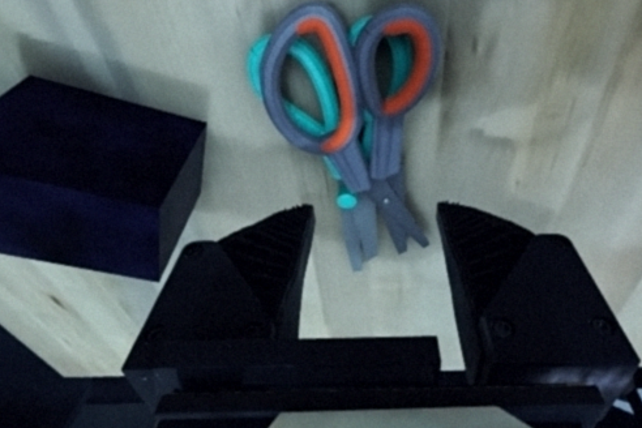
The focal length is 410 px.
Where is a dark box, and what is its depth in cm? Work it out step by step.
Position in the image: (116, 153)
Opposite edges: (58, 264), (89, 91)
Size in the image = sqrt((89 - 58)^2 + (264 - 91)^2) = 176 px
Real size ≈ 9.3 cm
Distance from the camera = focal length * real size / size in the image = 410 * 9.3 / 176 = 21.7 cm
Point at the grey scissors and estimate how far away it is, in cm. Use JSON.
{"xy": [351, 161], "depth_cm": 23.3}
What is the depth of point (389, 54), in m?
0.211
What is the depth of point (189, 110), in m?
0.233
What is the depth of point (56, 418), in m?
0.957
